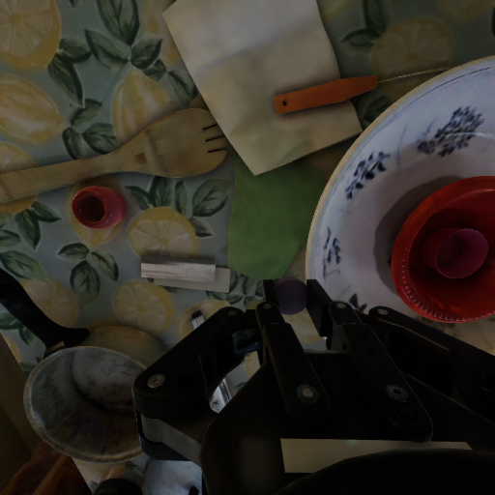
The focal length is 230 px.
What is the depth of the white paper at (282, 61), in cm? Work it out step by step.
Actual size ≈ 13.5 cm
Edges: (201, 94), (330, 42)
Apparent size = √((330 - 201)² + (94 - 42)²) = 139 px
Depth = focal length · actual size / apparent size = 230 · 13.5 / 139 = 22.3 cm
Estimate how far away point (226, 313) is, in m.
0.115
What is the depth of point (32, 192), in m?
0.254
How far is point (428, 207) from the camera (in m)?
0.214
